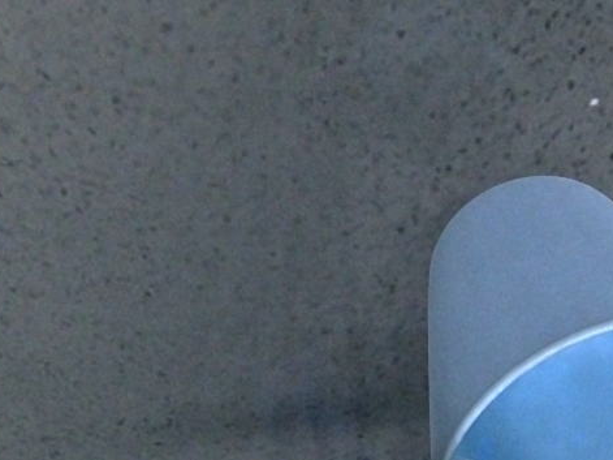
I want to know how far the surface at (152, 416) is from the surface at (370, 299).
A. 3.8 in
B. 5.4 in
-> A
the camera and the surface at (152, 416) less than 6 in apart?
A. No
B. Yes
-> A
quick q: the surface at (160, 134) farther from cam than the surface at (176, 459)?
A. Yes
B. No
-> B
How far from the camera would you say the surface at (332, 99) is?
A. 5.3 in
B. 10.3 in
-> B
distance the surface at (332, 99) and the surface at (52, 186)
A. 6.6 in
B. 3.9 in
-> B
